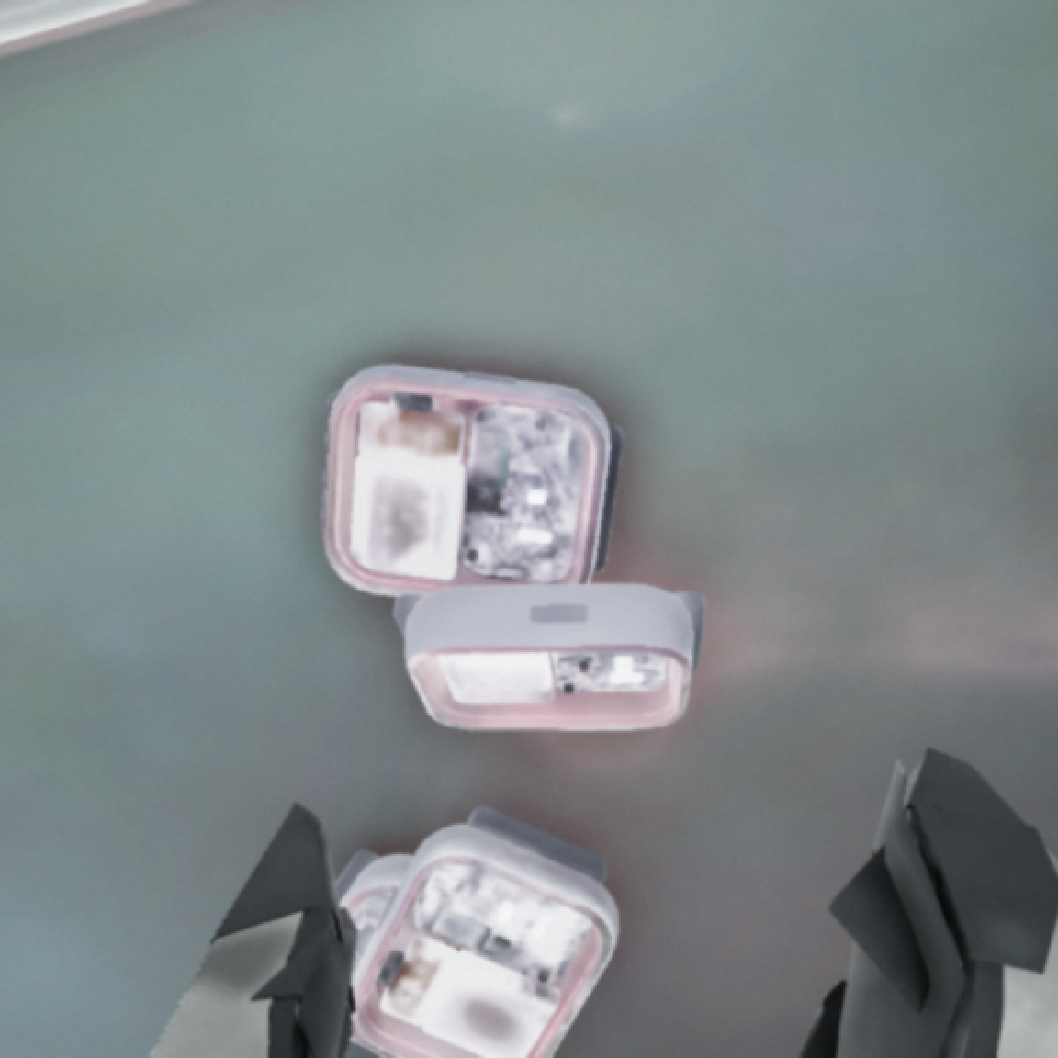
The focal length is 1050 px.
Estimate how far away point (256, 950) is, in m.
0.11
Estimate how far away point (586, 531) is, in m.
0.17
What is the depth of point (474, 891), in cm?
18.4
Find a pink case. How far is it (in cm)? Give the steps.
Pixel: (608, 669)
Edges: (405, 657), (699, 657)
Span in the image = 699 - 405 = 294 px
Actual span: about 4.5 cm
Depth = focal length * actual span / span in the image = 1050 * 4.5 / 294 = 16.1 cm
